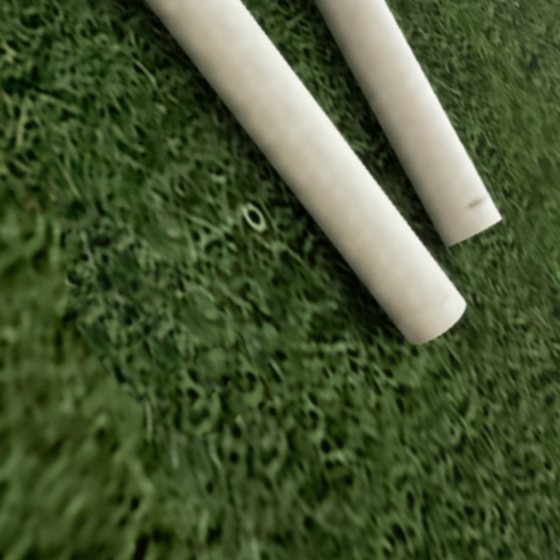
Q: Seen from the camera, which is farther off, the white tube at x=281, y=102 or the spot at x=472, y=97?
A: The spot at x=472, y=97.
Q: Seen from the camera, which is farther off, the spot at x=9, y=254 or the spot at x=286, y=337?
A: The spot at x=286, y=337.
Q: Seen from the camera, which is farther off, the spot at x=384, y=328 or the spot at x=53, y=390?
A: The spot at x=384, y=328.
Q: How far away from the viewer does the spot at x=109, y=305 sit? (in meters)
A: Roughly 0.300 m.
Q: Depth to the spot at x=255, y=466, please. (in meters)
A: Roughly 0.320 m.
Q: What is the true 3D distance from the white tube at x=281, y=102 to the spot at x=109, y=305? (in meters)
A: Roughly 0.116 m.
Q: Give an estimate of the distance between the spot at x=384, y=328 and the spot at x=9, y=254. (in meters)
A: Roughly 0.179 m.
